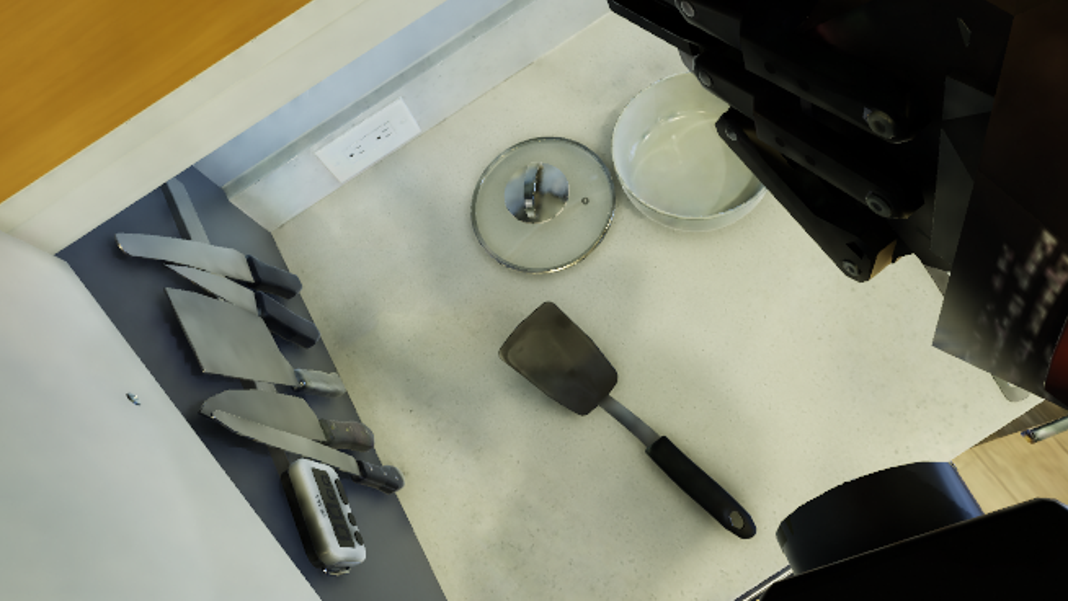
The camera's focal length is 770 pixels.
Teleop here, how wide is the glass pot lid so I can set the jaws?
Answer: 0.172 m
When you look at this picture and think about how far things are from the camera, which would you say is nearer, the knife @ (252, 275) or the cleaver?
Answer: the cleaver
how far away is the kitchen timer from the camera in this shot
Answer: 0.574 m
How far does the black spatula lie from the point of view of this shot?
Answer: 0.806 m
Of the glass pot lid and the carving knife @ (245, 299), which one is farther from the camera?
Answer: the glass pot lid
